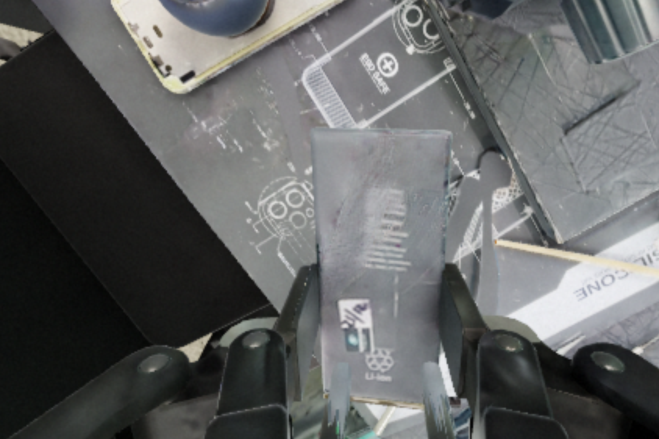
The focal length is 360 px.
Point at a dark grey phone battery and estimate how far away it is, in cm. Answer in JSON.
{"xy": [402, 219], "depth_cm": 10.7}
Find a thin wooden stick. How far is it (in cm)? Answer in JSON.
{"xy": [628, 266], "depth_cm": 28.7}
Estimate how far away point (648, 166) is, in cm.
24.8
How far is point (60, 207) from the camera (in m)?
0.580
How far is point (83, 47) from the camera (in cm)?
24.8
